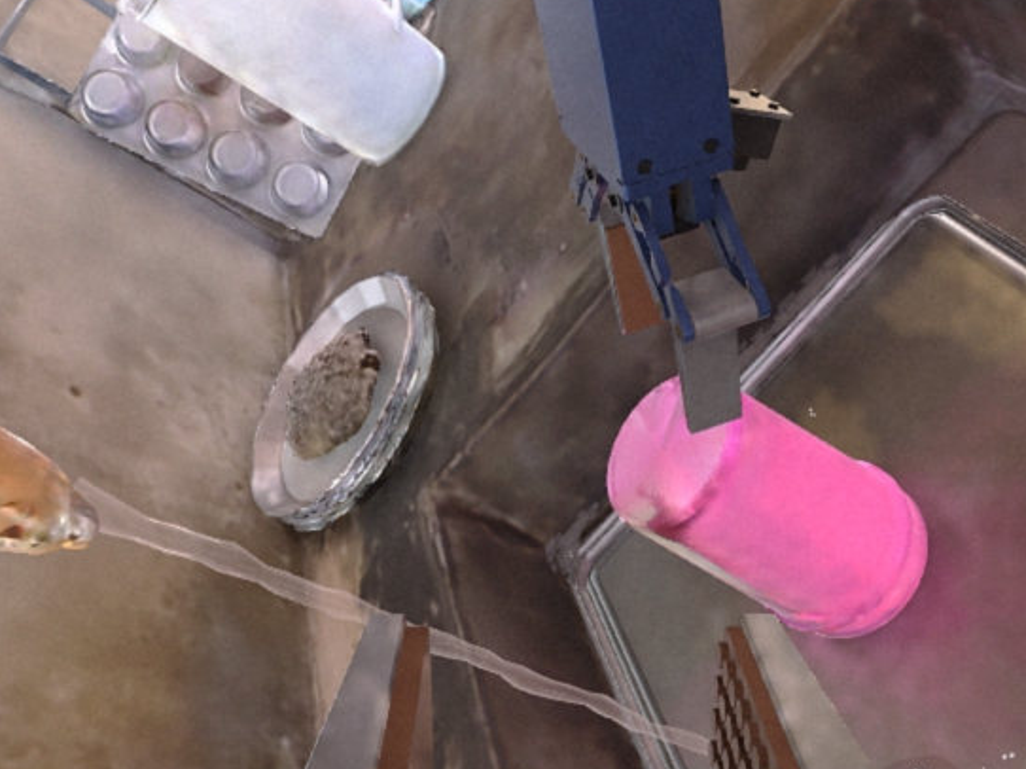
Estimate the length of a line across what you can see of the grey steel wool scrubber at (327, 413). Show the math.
Physical span ≈ 9.5 cm
Edges: (319, 456), (342, 335)
Span in the image = √((342 - 319)² + (456 - 335)²) = 123 px
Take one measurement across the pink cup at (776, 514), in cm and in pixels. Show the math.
Physical span ≈ 16.1 cm
Edges: (621, 428), (914, 591)
Span in the image = √((914 - 621)² + (591 - 428)²) = 335 px
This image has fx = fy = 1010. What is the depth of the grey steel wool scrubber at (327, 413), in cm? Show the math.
Distance = focal length · physical span / span in the image = 1010 · 9.5 / 123 = 78.0 cm
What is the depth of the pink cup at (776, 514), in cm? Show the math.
Distance = focal length · physical span / span in the image = 1010 · 16.1 / 335 = 48.5 cm
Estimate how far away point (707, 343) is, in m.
0.369
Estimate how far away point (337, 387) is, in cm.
75.3
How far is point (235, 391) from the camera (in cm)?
90.5
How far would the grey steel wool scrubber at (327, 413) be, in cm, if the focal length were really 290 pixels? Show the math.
Distance = focal length · physical span / span in the image = 290 · 9.5 / 123 = 22.4 cm
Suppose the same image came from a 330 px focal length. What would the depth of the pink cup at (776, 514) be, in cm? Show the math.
Distance = focal length · physical span / span in the image = 330 · 16.1 / 335 = 15.9 cm
